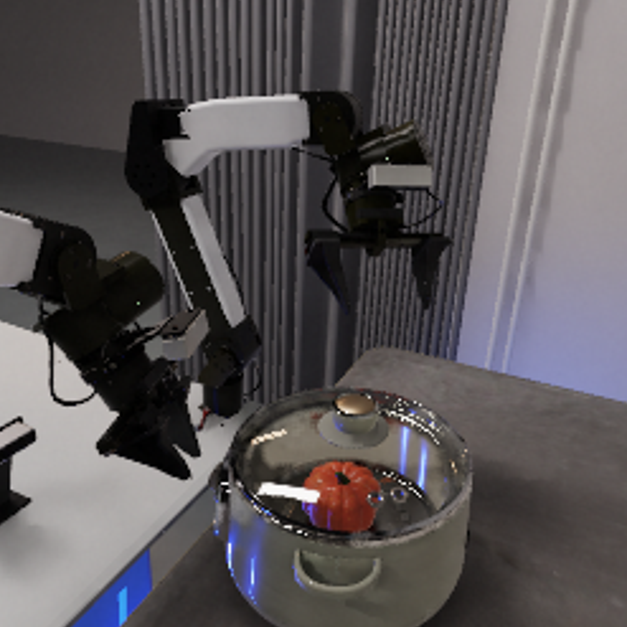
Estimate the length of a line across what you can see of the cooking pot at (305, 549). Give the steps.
Actual span ≈ 23.6 cm
Edges: (215, 536), (461, 573)
Apparent span = √((461 − 215)² + (573 − 536)²) = 249 px
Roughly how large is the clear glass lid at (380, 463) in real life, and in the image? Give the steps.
Actual span ≈ 22.8 cm
Edges: (231, 463), (471, 463)
Apparent span = 471 − 231 = 240 px
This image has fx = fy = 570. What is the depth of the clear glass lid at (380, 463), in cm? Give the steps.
Distance = focal length × actual span / apparent span = 570 × 22.8 / 240 = 54.1 cm
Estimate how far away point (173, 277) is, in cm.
209.2
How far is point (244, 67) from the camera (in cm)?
171.8
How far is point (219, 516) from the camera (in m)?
0.538
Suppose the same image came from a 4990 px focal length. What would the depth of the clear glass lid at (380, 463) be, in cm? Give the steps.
Distance = focal length × actual span / apparent span = 4990 × 22.8 / 240 = 474.1 cm
